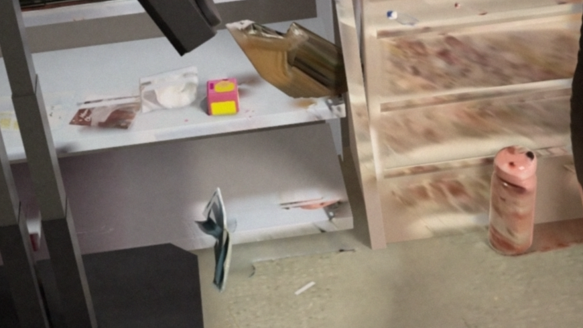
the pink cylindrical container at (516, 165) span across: 0.11m
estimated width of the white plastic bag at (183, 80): 0.09m
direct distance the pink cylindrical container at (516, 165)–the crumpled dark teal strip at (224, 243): 0.75m
